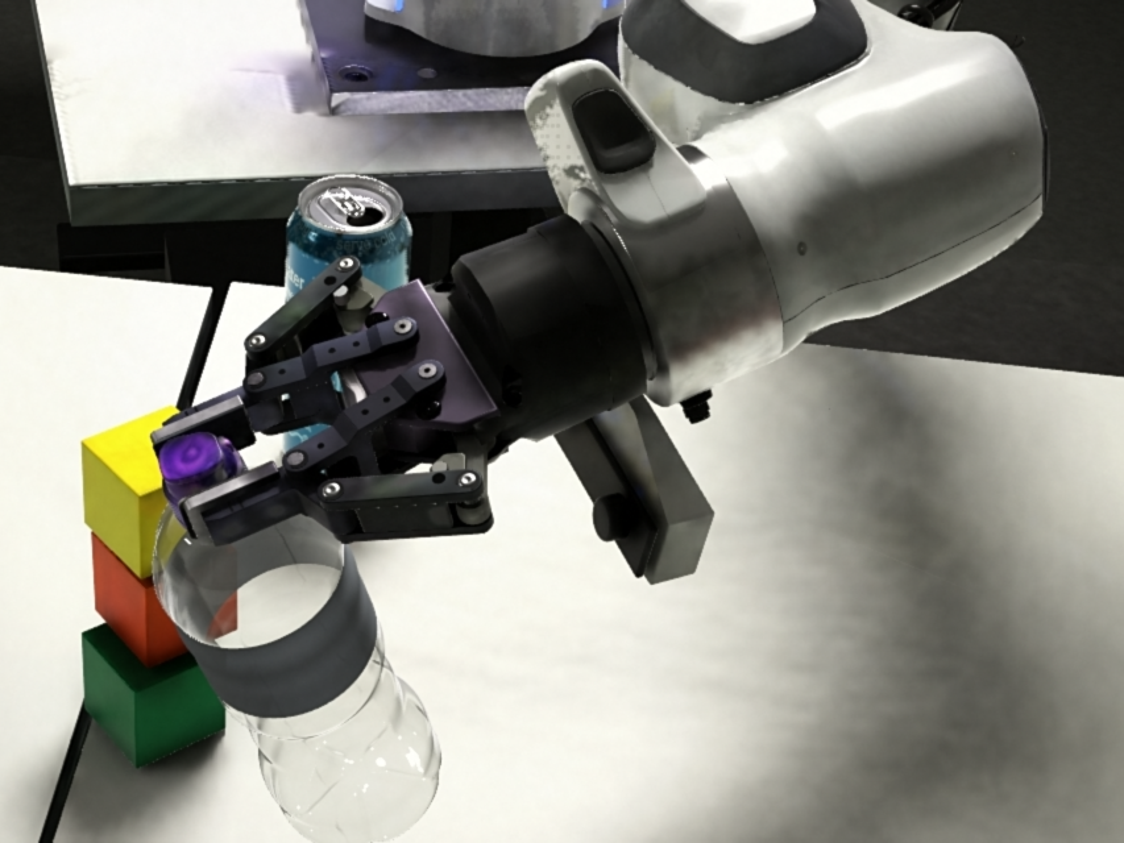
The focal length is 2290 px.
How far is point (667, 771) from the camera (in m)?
1.103
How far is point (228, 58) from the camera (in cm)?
161.1
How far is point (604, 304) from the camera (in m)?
0.814
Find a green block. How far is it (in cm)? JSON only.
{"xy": [153, 719], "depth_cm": 106.8}
